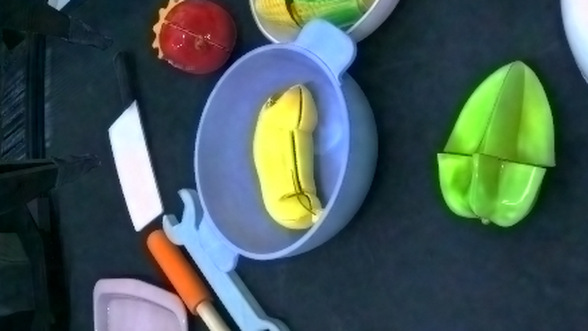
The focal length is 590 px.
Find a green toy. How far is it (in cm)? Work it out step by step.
Pixel: (491, 187)
Edges: (479, 219), (492, 157)
Span in pixels = sqrt((492 - 479)^2 + (219 - 157)^2) = 63 px
Actual span: about 2.8 cm
Depth = focal length * actual span / span in pixels = 590 * 2.8 / 63 = 26.2 cm
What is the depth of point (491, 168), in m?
0.25
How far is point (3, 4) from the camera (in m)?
0.23
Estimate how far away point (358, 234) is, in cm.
34.6
